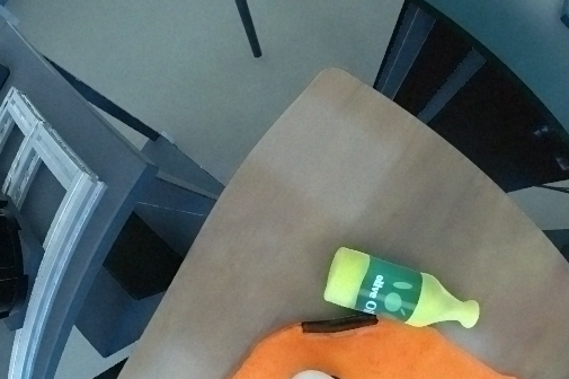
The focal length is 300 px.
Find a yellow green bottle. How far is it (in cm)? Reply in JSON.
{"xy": [414, 294], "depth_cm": 16.0}
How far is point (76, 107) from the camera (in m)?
0.187
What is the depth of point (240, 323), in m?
0.193
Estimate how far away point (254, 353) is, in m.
0.187
